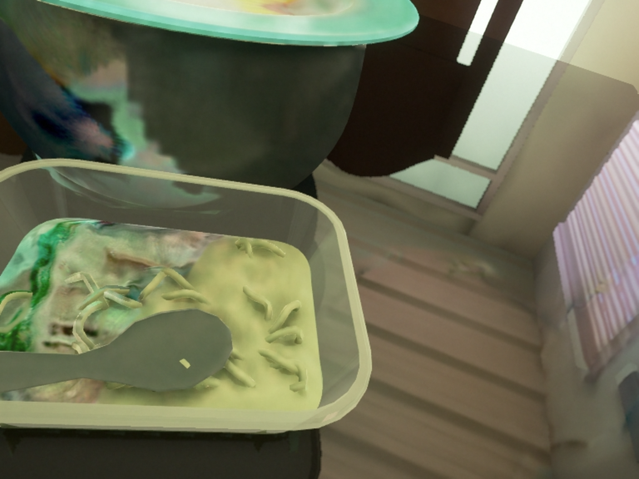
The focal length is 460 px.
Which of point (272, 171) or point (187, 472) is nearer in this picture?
point (187, 472)

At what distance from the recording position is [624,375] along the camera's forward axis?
0.230 meters

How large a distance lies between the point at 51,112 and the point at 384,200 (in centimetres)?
19.5

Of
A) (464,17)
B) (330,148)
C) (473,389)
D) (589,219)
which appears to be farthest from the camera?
(464,17)

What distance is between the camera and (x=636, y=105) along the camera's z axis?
2.198ft

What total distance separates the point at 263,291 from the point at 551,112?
19.41 inches

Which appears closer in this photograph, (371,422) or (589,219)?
(371,422)

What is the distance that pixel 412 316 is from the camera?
0.748 feet

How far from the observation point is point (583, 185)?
1.319ft

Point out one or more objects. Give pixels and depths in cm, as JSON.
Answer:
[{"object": "serving spoon", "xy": [156, 339], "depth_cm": 15.7}, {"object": "clear food container", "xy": [240, 202], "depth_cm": 21.4}]

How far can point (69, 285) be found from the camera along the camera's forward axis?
0.175m

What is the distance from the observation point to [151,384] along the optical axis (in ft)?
0.469

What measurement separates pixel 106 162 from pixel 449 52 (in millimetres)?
576

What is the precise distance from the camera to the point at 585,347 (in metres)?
0.240

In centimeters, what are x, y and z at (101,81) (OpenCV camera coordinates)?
(-8.6, -6.2, 18.1)

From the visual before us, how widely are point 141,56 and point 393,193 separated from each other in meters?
0.188

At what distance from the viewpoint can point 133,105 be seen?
0.610ft

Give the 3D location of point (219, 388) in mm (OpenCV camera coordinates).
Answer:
(-33, 49, 152)
